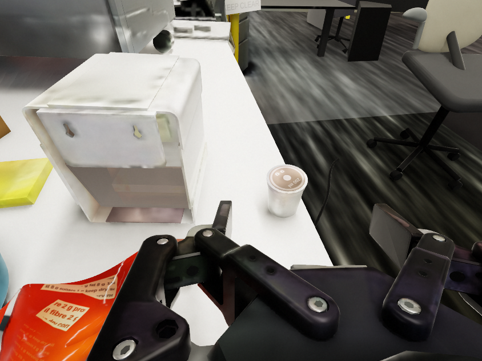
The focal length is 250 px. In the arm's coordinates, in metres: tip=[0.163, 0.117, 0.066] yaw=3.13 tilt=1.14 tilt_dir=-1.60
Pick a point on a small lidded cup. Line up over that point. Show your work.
Small lidded cup: at (281, 180)
Going straight down, the gripper lands at: (279, 275)
Error right in the image ≈ 0.004 m
Error up in the image ≈ 0.083 m
Image right, in the arm's axes = (cos(yaw), sin(yaw)) = (cos(3.13), sin(3.13)) = (-1.000, 0.012)
Image up, in the arm's axes = (-sin(yaw), cos(yaw)) = (-0.012, -1.000)
Move = error right × image right + error up × image up = 0.004 × (-1.000, 0.012) + 0.083 × (-0.012, -1.000) = (-0.005, -0.083) m
Target = tip + move = (0.163, 0.117) + (-0.005, -0.083) = (0.158, 0.034) m
Distance to move = √((-0.005)² + (-0.083)²) = 0.083 m
Lined up to begin with (within 0.02 m)? 0.083 ≥ 0.02, so no
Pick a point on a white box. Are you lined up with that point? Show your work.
White box: at (93, 132)
Going straight down, the gripper lands at: (279, 275)
Error right in the image ≈ -0.153 m
Error up in the image ≈ 0.050 m
Image right, in the arm's axes = (cos(yaw), sin(yaw)) = (cos(3.13), sin(3.13)) = (-1.000, 0.012)
Image up, in the arm's axes = (-sin(yaw), cos(yaw)) = (-0.012, -1.000)
Move = error right × image right + error up × image up = -0.153 × (-1.000, 0.012) + 0.050 × (-0.012, -1.000) = (0.152, -0.052) m
Target = tip + move = (0.163, 0.117) + (0.152, -0.052) = (0.315, 0.065) m
Distance to move = √(0.152² + (-0.052)²) = 0.161 m
Lined up (within 0.02 m)? 0.161 ≥ 0.02, so no
